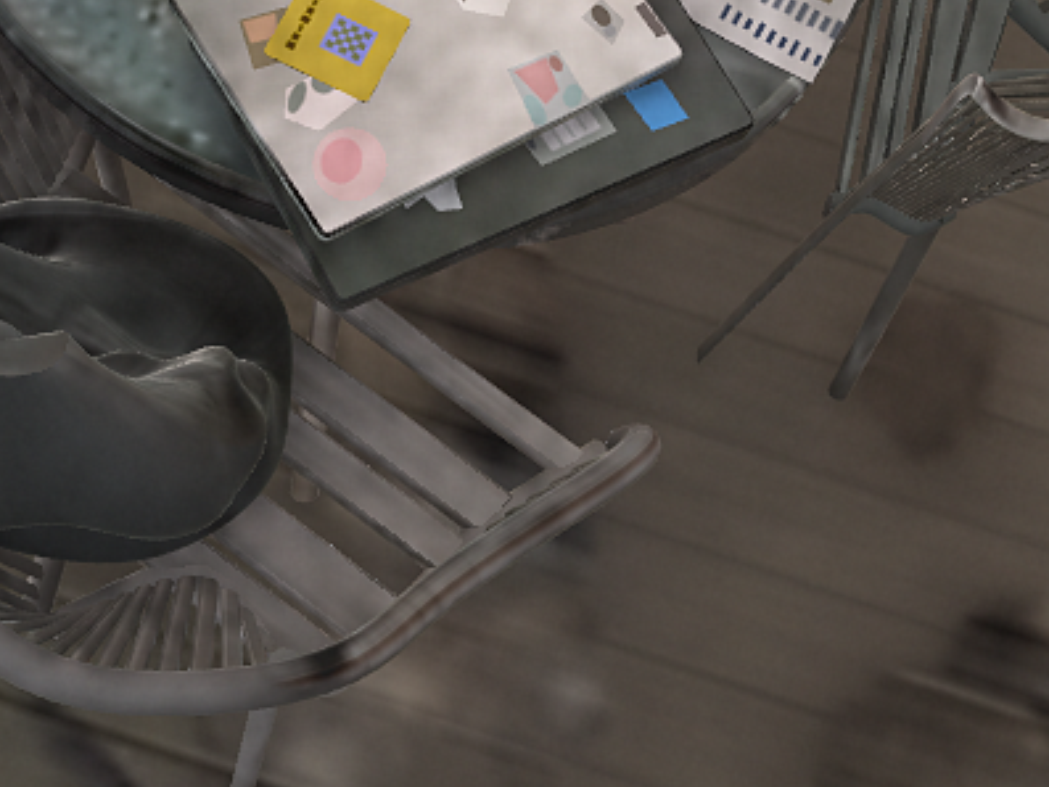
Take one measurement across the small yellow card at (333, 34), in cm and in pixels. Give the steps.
Actual span ≈ 8.4 cm
Edge pixels: (285, 10), (390, 63)
Span in pixels = √((390 − 285)² + (63 − 10)²) = 118 px
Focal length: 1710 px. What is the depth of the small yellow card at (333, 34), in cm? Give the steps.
Depth = focal length × actual span ÷ span in pixels = 1710 × 8.4 ÷ 118 = 121.7 cm
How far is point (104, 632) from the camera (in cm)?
125.3
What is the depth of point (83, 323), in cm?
117.4
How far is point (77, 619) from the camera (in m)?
1.321
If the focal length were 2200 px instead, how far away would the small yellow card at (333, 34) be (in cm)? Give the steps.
Depth = focal length × actual span ÷ span in pixels = 2200 × 8.4 ÷ 118 = 156.6 cm
